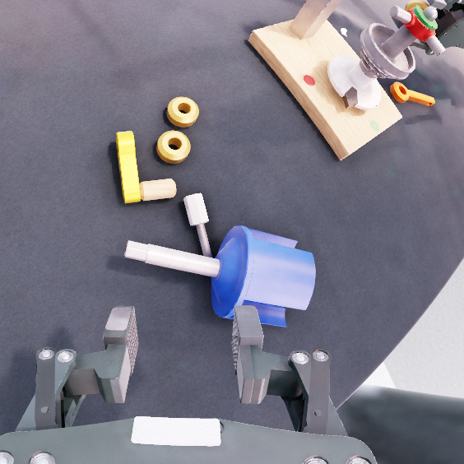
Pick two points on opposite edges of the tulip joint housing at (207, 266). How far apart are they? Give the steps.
Real size ≈ 12.0 cm
Edges: (124, 253), (314, 285)
Apparent size = √((314 − 124)² + (285 − 253)²) = 193 px
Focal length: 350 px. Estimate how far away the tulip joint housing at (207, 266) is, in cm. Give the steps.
Depth = focal length × real size ÷ apparent size = 350 × 12.0 ÷ 193 = 21.8 cm
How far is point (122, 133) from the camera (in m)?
0.24
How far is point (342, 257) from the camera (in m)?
0.29
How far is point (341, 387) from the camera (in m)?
0.27
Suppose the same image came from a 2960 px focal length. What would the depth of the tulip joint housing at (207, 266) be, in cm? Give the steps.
Depth = focal length × real size ÷ apparent size = 2960 × 12.0 ÷ 193 = 184.0 cm
